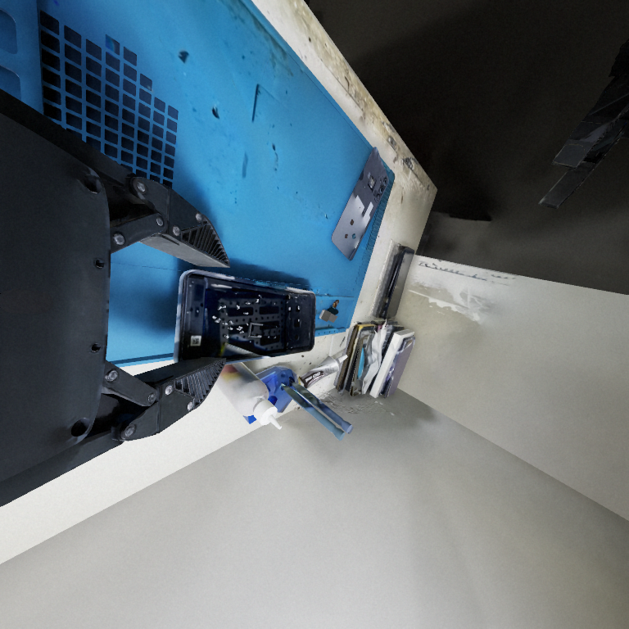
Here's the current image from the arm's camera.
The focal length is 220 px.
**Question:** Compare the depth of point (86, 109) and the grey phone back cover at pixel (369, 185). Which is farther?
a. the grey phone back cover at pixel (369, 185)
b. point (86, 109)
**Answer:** a.

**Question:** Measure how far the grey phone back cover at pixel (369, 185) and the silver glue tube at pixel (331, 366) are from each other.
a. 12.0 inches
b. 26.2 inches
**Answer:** a.

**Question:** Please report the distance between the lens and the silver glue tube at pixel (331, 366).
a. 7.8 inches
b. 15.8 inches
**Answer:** b.

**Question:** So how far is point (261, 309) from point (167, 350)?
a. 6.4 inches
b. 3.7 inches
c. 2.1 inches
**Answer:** b.

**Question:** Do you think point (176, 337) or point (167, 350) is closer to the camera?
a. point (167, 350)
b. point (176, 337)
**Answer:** b.

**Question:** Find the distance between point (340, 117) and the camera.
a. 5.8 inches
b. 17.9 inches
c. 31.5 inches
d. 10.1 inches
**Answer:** d.

